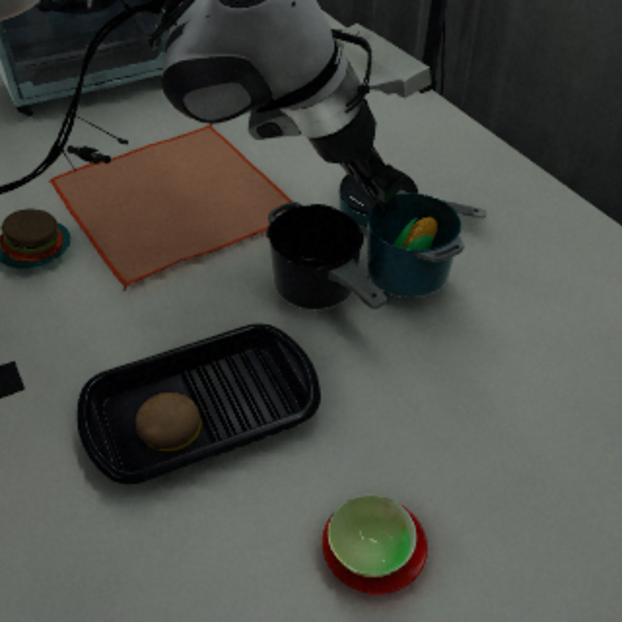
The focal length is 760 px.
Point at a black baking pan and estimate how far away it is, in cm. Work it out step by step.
Pixel: (249, 385)
Edge pixels: (81, 440), (312, 363)
Apparent size = √((312 - 81)² + (440 - 363)²) = 243 px
Actual size ≈ 25.7 cm
Distance = focal length × actual size / apparent size = 760 × 25.7 / 243 = 80.4 cm
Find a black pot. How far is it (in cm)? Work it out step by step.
Pixel: (306, 261)
Edge pixels: (324, 204), (327, 308)
Apparent size = √((327 - 324)² + (308 - 204)²) = 104 px
Actual size ≈ 13.5 cm
Distance = focal length × actual size / apparent size = 760 × 13.5 / 104 = 98.7 cm
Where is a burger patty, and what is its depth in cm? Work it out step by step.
Pixel: (45, 228)
Edge pixels: (2, 227), (57, 227)
Apparent size = 57 - 2 = 55 px
Actual size ≈ 6.8 cm
Distance = focal length × actual size / apparent size = 760 × 6.8 / 55 = 94.0 cm
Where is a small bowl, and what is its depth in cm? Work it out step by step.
Pixel: (370, 525)
Edge pixels: (328, 536), (415, 536)
Apparent size = 415 - 328 = 87 px
Actual size ≈ 8.0 cm
Distance = focal length × actual size / apparent size = 760 × 8.0 / 87 = 69.9 cm
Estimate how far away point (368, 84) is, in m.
0.812
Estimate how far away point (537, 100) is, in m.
1.264
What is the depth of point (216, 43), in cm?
71.4
